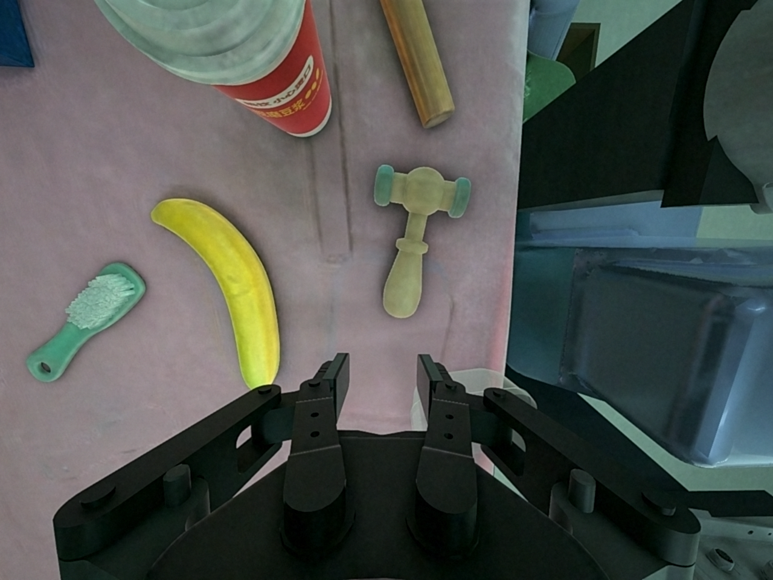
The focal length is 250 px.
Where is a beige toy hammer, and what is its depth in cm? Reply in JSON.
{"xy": [418, 197], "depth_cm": 18.4}
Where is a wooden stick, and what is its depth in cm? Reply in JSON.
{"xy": [403, 29], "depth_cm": 16.9}
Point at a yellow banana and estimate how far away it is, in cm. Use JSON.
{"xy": [230, 260], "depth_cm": 19.6}
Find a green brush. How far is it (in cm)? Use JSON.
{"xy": [118, 298], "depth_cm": 22.3}
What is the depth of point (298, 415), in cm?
7.5
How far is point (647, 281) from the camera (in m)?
0.29
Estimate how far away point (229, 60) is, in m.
0.09
